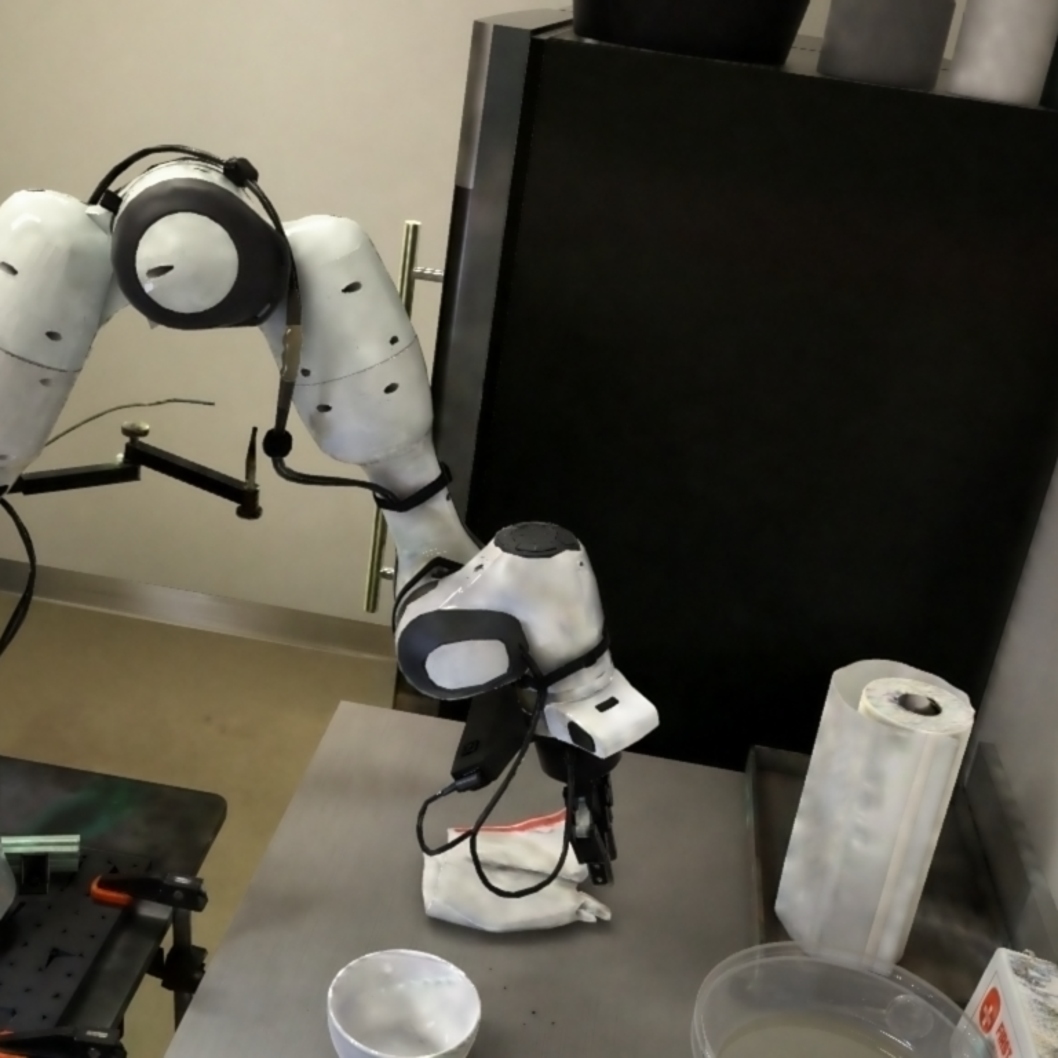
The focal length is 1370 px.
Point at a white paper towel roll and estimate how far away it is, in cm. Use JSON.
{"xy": [847, 820], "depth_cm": 132.2}
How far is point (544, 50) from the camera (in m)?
1.49
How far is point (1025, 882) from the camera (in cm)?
140.0
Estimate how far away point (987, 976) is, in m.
1.25
